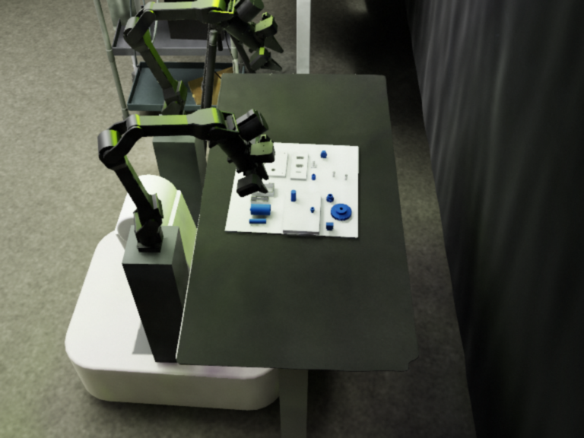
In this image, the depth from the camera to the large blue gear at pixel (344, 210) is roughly 6 ft.
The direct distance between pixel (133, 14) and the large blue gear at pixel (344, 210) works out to 6 ft.
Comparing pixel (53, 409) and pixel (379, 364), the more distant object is pixel (53, 409).
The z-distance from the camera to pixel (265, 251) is 6 ft.
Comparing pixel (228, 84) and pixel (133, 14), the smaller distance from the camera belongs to pixel (228, 84).
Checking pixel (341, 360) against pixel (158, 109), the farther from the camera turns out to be pixel (158, 109).
